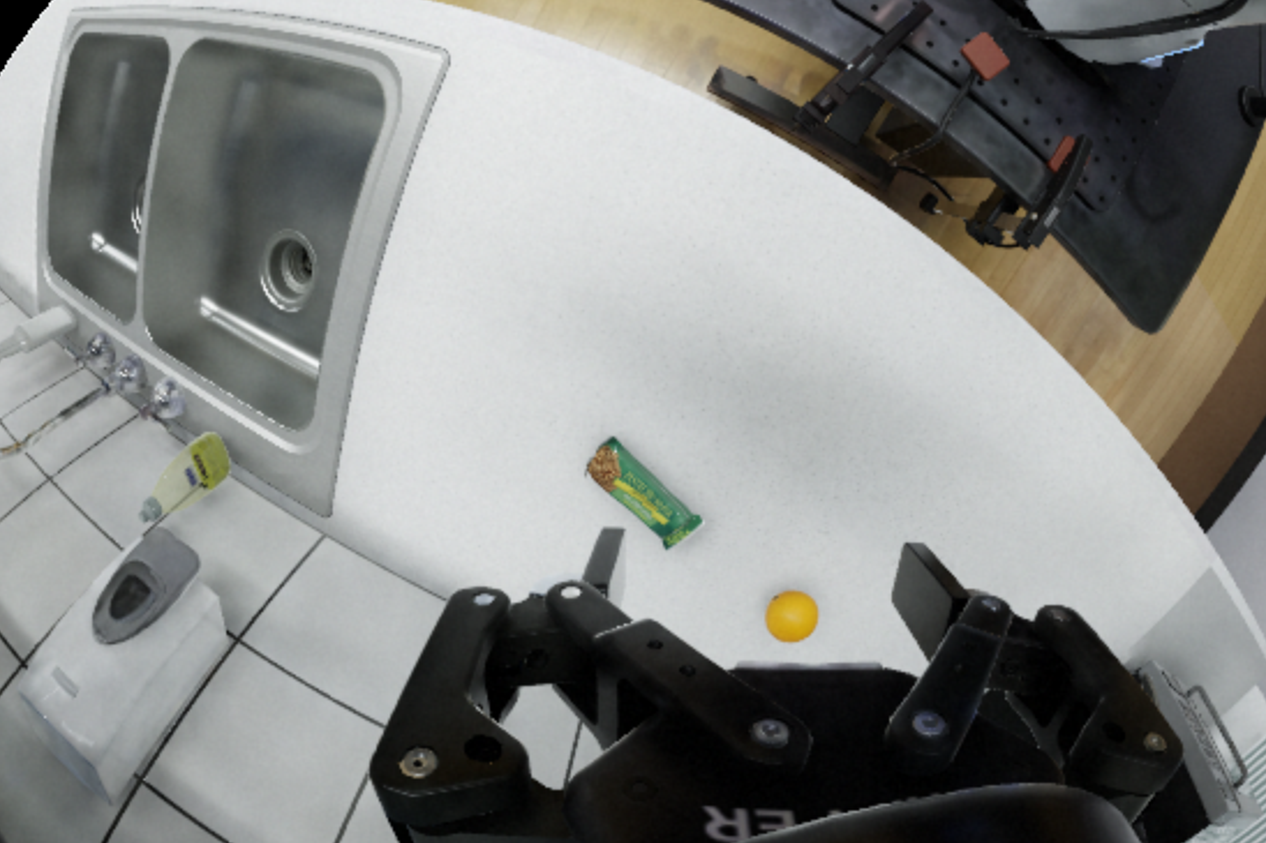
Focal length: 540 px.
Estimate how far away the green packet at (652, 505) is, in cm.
53.6
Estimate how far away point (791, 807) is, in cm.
6.4
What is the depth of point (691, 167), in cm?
36.9
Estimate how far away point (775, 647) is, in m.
0.629
